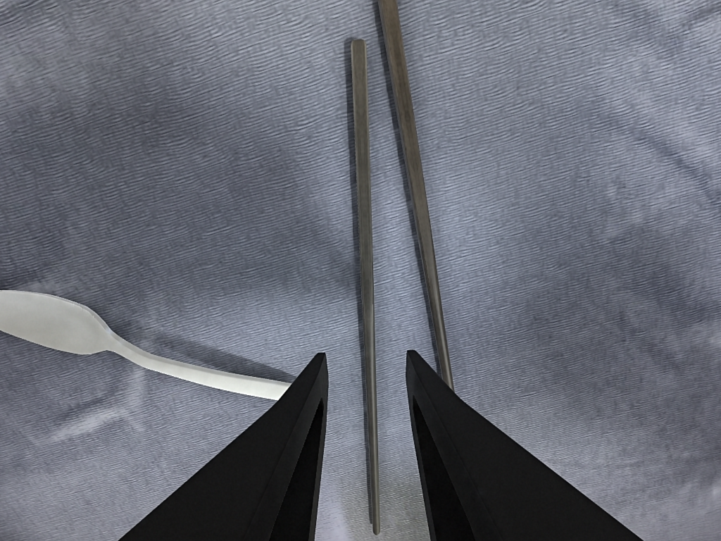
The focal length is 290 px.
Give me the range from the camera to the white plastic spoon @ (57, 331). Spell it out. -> one hundred forty-one millimetres
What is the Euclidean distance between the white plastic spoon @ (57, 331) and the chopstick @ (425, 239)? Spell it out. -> one hundred eighty-one millimetres
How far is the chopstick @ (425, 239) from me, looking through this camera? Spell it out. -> one hundred twenty-nine millimetres
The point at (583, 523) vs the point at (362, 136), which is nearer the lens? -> the point at (583, 523)
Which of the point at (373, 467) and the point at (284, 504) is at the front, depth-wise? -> the point at (284, 504)
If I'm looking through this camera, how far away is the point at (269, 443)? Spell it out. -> fifty-seven millimetres
